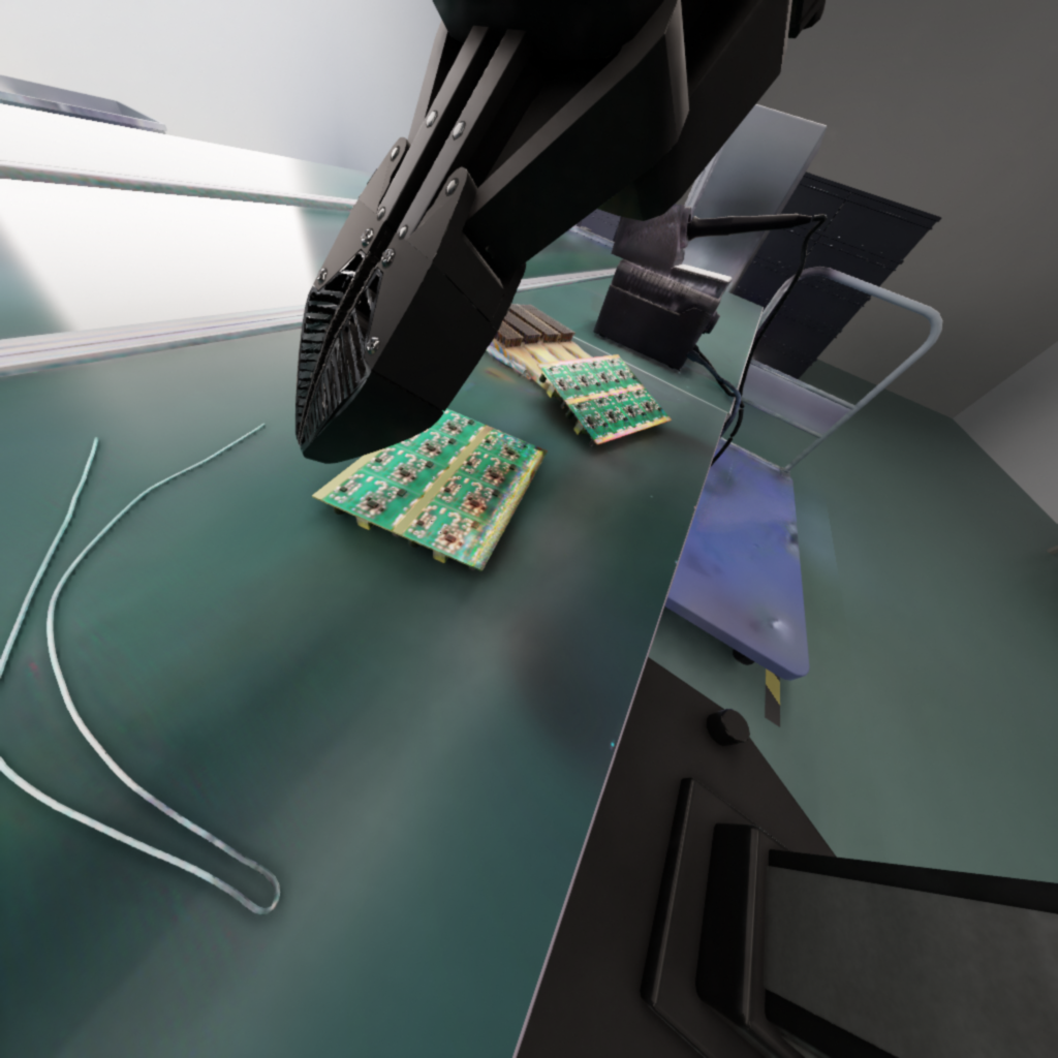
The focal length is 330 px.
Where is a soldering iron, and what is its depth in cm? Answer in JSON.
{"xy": [738, 224], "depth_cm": 39.9}
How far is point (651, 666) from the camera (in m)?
0.664
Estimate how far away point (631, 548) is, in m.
0.224
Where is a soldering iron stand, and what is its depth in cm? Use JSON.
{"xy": [633, 245], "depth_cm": 43.5}
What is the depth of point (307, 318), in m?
0.114
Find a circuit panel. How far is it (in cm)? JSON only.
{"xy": [472, 461], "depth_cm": 22.0}
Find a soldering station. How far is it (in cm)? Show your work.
Position in the image: (668, 310)
Edge pixels: (605, 297), (701, 333)
Size in pixels = sqrt((701 - 605)**2 + (333 - 297)**2) = 103 px
Actual size ~ 14.4 cm
Depth = focal length * actual size / size in pixels = 330 * 14.4 / 103 = 46.1 cm
